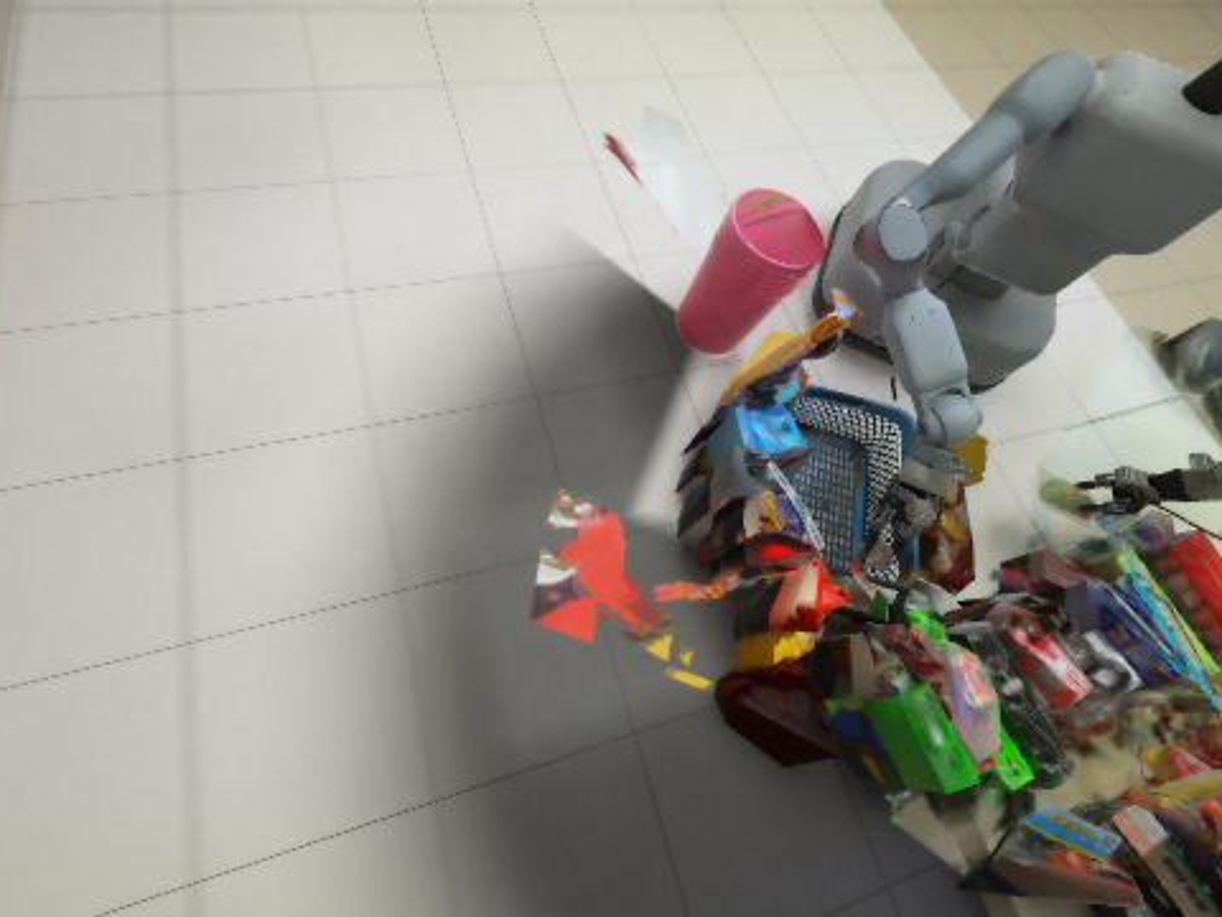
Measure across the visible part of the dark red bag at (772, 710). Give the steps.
Real span ≈ 19.6 cm
Opposite edges: (762, 675), (790, 768)
Span in pixels = sqrt((790 - 762)^2 + (768 - 675)^2) = 97 px
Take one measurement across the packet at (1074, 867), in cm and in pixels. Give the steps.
Real span ≈ 14.0 cm
Opposite edges: (1060, 898), (1095, 825)
Span in pixels = sqrt((1095 - 1060)^2 + (898 - 825)^2) = 81 px
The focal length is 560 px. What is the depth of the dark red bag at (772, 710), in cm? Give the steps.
Depth = focal length * real span / span in pixels = 560 * 19.6 / 97 = 113.2 cm
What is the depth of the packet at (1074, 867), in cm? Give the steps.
Depth = focal length * real span / span in pixels = 560 * 14.0 / 81 = 96.8 cm
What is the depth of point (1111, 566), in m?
1.24
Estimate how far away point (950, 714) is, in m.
1.01
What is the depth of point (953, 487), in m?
1.34
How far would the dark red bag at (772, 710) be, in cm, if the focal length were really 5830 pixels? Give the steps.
Depth = focal length * real span / span in pixels = 5830 * 19.6 / 97 = 1178.0 cm
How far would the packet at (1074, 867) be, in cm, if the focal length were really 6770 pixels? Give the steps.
Depth = focal length * real span / span in pixels = 6770 * 14.0 / 81 = 1170.1 cm
